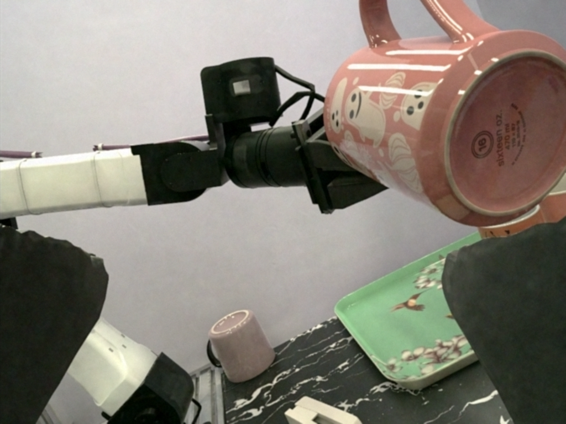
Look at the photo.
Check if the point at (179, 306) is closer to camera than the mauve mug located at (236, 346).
No
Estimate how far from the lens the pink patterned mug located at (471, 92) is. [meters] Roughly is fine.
0.17 meters
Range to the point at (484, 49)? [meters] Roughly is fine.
0.17 meters
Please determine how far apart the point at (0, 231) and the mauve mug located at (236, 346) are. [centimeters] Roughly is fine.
65 centimeters
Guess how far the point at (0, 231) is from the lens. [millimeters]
67 millimeters
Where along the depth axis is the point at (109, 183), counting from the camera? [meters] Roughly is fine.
0.41 meters
